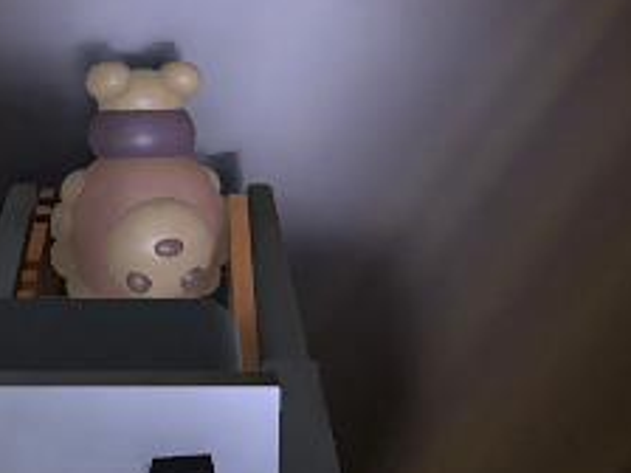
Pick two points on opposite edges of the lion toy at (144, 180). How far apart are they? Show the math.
True size ≈ 2.4 cm
Endpoints: (65, 180), (219, 180)
Size in the image = 219 − 65 = 154 px
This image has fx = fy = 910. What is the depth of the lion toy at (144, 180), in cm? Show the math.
Depth = focal length × true size ÷ size in the image = 910 × 2.4 ÷ 154 = 14.2 cm
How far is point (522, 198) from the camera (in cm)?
17.2
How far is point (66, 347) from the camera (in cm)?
6.0
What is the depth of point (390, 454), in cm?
17.9
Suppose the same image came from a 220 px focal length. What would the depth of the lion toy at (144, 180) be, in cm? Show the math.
Depth = focal length × true size ÷ size in the image = 220 × 2.4 ÷ 154 = 3.4 cm
